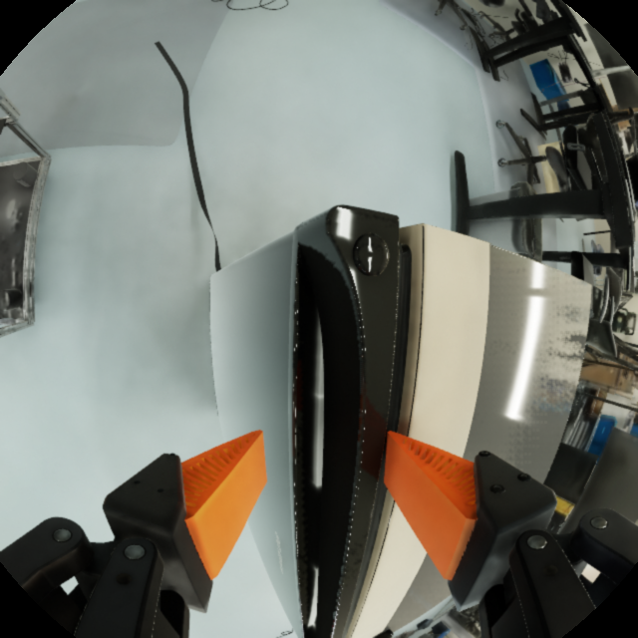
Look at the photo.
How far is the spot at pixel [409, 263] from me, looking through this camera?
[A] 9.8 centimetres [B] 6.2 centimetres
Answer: [A] 9.8 centimetres
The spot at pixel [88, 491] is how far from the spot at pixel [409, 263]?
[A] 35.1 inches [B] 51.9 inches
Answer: [B] 51.9 inches
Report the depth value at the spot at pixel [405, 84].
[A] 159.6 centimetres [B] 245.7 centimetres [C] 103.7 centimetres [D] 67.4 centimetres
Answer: [C] 103.7 centimetres
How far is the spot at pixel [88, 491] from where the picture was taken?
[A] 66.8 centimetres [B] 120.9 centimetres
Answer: [A] 66.8 centimetres
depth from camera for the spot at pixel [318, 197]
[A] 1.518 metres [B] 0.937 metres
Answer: [B] 0.937 metres
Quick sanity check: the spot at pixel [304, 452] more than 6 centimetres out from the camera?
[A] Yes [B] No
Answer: [A] Yes
